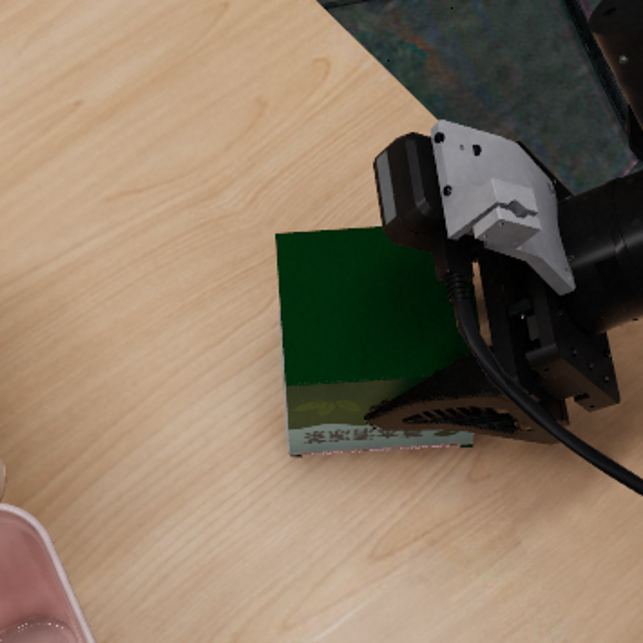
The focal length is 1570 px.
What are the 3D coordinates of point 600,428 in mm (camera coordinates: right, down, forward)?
(126, 48, 721)

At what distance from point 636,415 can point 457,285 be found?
0.171 metres

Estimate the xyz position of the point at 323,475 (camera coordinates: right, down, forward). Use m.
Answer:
(0.001, 0.069, 0.710)

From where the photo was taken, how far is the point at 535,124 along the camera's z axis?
4.992 feet

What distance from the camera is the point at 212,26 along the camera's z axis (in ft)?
2.713

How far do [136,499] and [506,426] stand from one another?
0.553ft

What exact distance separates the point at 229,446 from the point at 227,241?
0.108m

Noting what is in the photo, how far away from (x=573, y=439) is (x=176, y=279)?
24.8 cm

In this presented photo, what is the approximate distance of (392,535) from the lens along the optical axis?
69.8 cm

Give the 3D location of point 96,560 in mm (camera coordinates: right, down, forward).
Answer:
(-99, 106, 692)

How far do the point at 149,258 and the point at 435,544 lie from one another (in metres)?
0.197

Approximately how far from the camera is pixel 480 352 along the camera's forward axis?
1.904 feet

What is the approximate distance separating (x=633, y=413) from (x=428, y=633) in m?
0.140

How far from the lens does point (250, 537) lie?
69.7 cm

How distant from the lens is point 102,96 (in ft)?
2.646

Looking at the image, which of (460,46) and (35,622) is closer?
(35,622)

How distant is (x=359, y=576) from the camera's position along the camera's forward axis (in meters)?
0.689

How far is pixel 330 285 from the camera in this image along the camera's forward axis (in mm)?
669

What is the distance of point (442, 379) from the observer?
642 millimetres
